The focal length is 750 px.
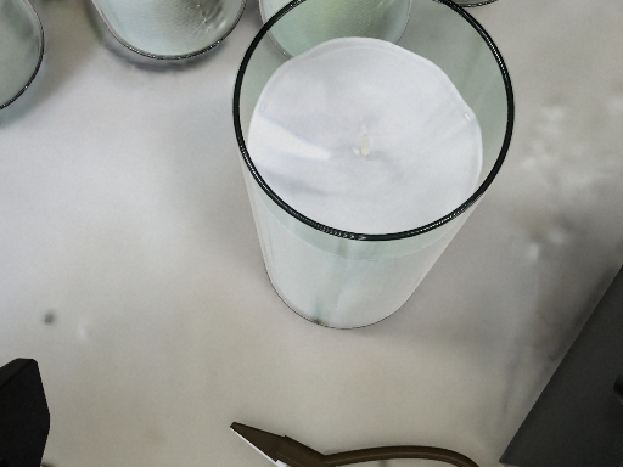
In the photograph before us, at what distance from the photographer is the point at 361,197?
21.1 centimetres

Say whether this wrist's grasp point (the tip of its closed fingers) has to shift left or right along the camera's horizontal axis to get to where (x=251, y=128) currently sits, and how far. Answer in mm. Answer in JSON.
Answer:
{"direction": "left", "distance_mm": 20}

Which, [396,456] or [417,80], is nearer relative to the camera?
[417,80]

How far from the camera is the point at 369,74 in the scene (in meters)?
0.22

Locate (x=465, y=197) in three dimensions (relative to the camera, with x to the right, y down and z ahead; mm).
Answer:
(43, -10, 207)

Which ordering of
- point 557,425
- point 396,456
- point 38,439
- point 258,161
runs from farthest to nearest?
point 396,456 > point 557,425 > point 258,161 > point 38,439

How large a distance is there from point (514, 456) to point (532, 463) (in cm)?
2.0

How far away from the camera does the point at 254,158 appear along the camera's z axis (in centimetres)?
21.0

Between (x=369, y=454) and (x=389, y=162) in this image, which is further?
(x=369, y=454)

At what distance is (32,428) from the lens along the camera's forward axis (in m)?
0.11

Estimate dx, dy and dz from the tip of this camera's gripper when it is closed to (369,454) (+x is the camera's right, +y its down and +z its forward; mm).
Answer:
(20, 64, 186)

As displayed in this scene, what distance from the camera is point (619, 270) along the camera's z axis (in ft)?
1.05

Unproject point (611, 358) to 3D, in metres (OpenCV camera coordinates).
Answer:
(0.109, 0.045, 0.273)

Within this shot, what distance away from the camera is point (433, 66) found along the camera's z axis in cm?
21.7

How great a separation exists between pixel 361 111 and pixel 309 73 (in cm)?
1.9

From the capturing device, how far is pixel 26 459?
0.358 feet

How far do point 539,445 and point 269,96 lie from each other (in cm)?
16.6

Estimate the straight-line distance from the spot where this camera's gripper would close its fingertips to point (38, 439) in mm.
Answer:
45

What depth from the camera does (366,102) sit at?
0.22 meters

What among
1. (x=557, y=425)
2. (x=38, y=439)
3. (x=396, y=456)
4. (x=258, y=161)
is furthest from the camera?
(x=396, y=456)

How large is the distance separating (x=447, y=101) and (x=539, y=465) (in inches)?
5.41

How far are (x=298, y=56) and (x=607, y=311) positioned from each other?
0.17 meters

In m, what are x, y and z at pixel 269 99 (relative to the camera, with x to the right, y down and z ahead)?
(-0.012, -0.039, 0.214)

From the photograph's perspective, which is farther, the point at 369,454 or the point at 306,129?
the point at 369,454

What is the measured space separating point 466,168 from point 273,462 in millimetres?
157

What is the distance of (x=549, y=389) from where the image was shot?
0.30 m

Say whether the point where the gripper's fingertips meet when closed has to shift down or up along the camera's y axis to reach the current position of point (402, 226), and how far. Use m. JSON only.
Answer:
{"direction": "up", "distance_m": 0.027}
